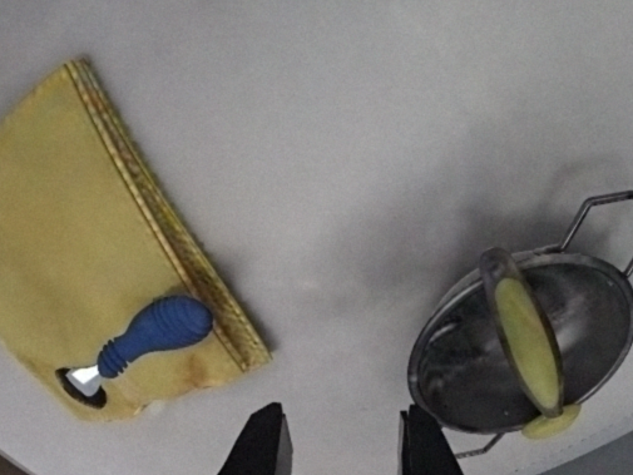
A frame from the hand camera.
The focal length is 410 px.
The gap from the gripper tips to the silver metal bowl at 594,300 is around 0.119 metres.
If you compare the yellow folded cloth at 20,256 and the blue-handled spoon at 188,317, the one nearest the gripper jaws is the blue-handled spoon.
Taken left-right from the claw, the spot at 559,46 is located 0.071 metres to the right.
